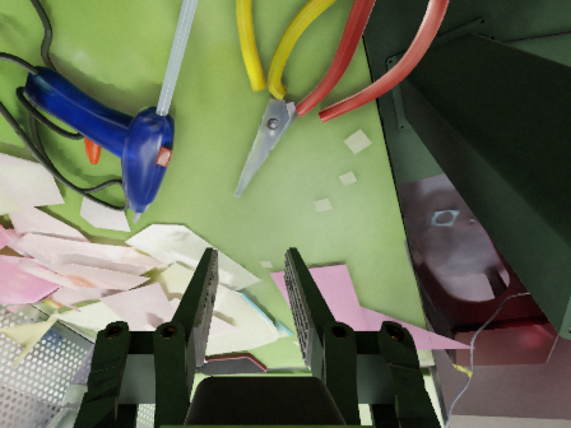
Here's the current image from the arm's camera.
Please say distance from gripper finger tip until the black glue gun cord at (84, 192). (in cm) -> The fingertips are 19.4 cm from the black glue gun cord at (84, 192).
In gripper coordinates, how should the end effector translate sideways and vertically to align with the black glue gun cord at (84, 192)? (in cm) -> To center the black glue gun cord at (84, 192) on the tool axis, the gripper moves 16.3 cm to the left and 2.0 cm up.
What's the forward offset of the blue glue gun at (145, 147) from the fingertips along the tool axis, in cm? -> Still 5.2 cm.
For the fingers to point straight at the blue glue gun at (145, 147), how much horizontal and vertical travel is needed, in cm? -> Correction is 7.9 cm to the left and 7.0 cm up.
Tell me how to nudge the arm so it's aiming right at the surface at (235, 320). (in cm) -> Translate 2.0 cm to the left and 19.3 cm down.
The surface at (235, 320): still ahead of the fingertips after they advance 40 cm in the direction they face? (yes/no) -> no
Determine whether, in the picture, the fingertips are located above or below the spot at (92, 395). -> In the picture, the fingertips are above the spot at (92, 395).
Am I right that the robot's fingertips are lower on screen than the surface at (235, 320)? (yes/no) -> No.
